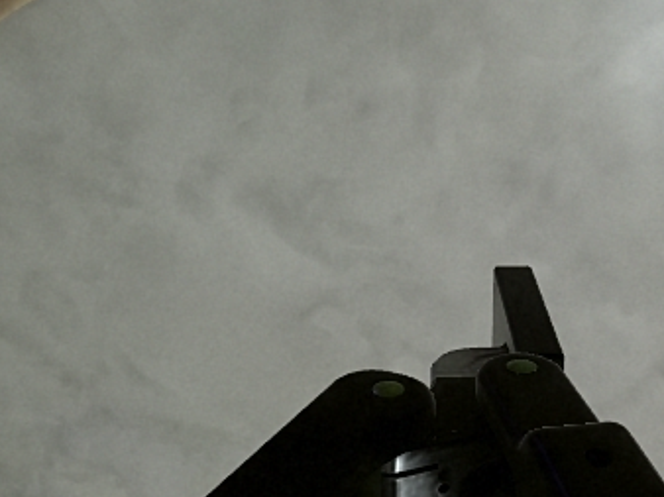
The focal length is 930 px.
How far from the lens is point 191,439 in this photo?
583 mm

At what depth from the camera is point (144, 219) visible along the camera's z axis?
49.8 centimetres

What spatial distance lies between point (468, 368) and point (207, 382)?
0.434 m

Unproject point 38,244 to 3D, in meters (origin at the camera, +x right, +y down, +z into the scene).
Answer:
(-0.156, -0.002, 0.517)

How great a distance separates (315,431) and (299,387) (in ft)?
1.448

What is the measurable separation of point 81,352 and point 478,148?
10.39 inches

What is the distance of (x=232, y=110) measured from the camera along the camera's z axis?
456mm

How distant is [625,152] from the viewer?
1.434 feet

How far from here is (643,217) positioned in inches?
17.89

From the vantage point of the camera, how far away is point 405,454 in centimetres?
11.6

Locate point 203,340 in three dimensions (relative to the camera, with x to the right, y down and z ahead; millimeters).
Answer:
(-72, 52, 538)

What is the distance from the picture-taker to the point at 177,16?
434mm

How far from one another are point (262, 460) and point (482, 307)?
0.403 m

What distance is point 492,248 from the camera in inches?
18.79

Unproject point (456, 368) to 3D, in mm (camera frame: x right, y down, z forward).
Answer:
(18, 18, 136)

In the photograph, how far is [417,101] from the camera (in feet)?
1.440

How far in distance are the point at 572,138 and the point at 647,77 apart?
45mm

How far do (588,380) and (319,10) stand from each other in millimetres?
253
